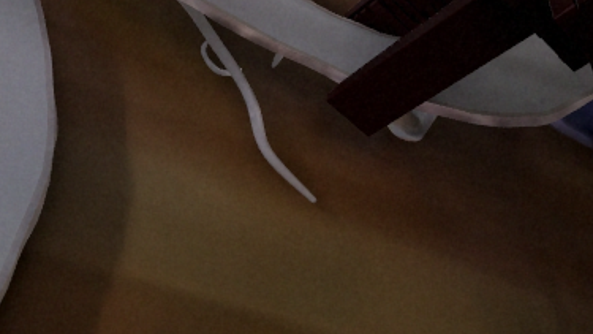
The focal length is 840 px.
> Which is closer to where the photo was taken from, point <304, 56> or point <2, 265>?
point <2, 265>
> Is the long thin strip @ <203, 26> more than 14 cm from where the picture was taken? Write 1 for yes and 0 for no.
1
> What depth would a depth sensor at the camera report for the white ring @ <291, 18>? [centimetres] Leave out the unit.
31
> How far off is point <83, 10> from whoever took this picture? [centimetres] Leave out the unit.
30
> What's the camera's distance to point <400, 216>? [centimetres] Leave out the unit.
31
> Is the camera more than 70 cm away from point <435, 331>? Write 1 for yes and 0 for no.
0
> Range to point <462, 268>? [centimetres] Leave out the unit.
31
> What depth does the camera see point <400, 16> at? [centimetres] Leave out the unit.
32
